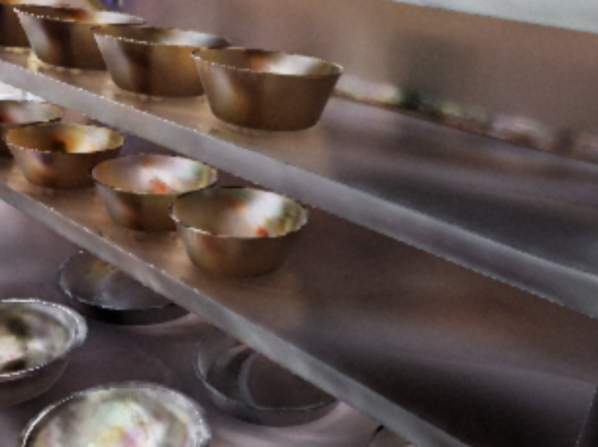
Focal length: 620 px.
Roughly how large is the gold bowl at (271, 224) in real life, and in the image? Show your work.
Real size ≈ 11.8 cm
Edge pixels: (178, 232), (301, 232)
Apparent size = 301 - 178 = 123 px
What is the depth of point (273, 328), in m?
0.542
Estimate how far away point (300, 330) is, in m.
0.545
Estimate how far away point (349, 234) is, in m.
0.760
